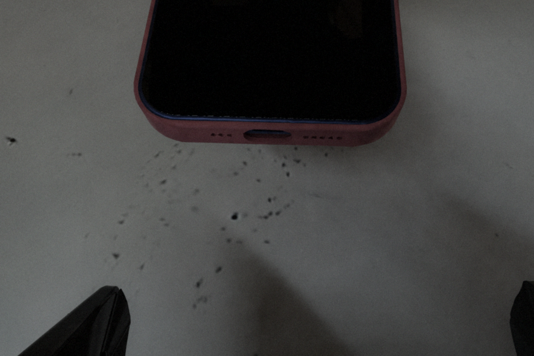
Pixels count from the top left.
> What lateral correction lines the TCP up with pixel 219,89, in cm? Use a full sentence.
The side offset from the fingertips to pixel 219,89 works out to 2.6 centimetres left.
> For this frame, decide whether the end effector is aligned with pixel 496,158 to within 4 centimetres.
Nope
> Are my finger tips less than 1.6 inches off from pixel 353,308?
Nope
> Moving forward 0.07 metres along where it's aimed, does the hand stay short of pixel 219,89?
Nope
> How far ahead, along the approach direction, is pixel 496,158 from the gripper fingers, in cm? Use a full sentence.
The forward distance from the fingertips along the approach axis to pixel 496,158 is 9.5 centimetres.
